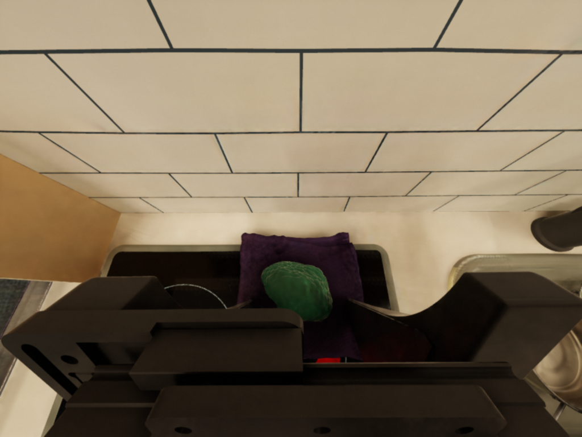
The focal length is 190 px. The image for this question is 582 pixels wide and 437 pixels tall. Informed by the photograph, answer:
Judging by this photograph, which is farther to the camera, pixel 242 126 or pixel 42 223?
pixel 42 223

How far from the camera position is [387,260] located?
0.183 m

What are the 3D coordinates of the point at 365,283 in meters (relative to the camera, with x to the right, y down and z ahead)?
(0.069, 0.060, 0.175)

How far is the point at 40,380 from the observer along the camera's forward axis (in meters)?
0.153

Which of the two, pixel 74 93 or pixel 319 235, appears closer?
pixel 74 93

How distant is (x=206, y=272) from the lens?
18.0 centimetres

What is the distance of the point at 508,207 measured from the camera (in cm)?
19.9

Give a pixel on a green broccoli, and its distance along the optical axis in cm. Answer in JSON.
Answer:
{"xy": [298, 283], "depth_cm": 11.7}

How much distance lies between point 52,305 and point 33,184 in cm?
16.9

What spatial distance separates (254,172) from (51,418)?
23.7cm

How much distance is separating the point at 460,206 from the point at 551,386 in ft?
0.685

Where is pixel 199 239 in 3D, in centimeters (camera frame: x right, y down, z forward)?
(-9.5, 2.2, 19.7)

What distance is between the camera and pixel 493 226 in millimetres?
200

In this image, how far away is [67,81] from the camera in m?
0.081

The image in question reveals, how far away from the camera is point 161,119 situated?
9.9 cm

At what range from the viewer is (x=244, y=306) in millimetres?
125

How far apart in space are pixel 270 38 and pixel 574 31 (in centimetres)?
10.7
